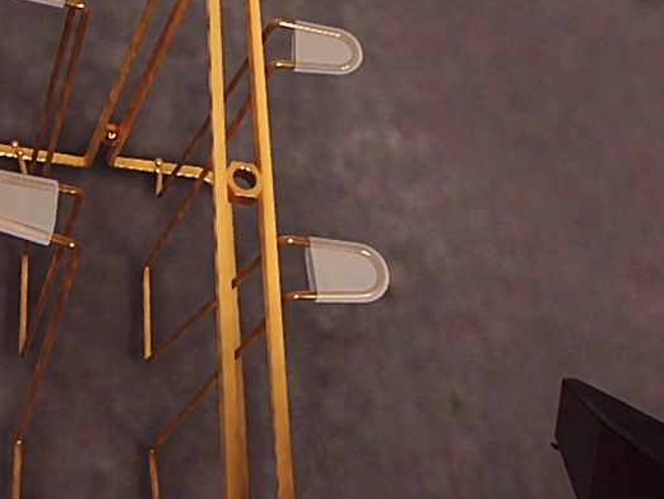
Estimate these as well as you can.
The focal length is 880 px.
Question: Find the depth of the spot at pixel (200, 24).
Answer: 467 millimetres

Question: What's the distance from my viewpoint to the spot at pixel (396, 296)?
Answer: 436 millimetres

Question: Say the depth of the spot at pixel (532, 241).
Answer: 491 millimetres

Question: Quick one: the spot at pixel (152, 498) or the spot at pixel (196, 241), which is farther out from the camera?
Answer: The spot at pixel (196, 241)

